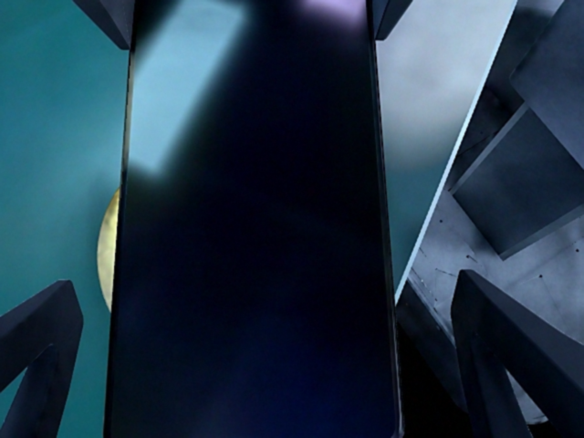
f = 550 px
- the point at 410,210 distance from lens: 24.8 cm
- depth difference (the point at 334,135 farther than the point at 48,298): 3.3 cm
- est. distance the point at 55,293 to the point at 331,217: 6.7 cm
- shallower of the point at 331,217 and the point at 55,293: the point at 55,293
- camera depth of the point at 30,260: 23.9 cm
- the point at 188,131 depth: 14.7 cm
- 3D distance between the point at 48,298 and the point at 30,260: 14.1 cm
